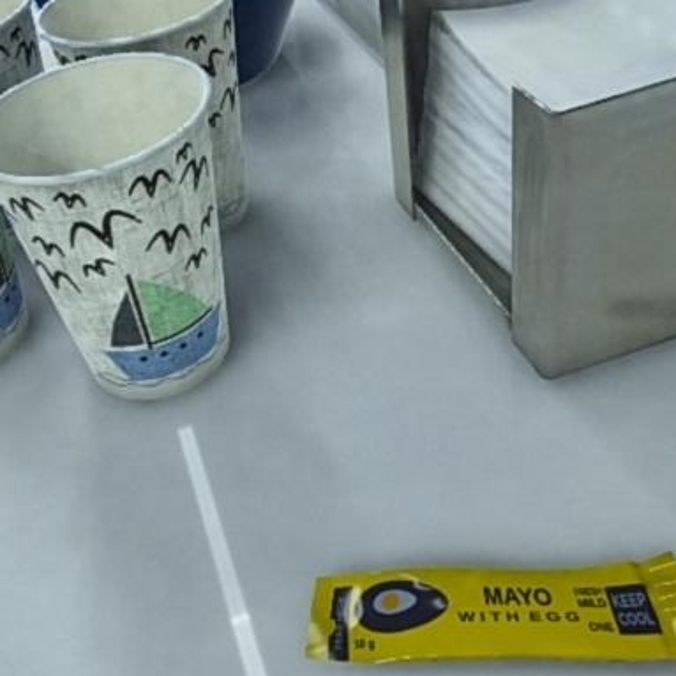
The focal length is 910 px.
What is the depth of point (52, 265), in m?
0.315
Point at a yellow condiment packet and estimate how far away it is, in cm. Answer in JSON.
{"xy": [660, 595], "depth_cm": 25.4}
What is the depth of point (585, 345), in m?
0.324
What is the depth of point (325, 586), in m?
0.278
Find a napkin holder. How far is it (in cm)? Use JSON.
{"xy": [650, 173], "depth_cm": 28.6}
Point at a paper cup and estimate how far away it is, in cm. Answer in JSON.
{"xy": [124, 156], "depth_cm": 36.8}
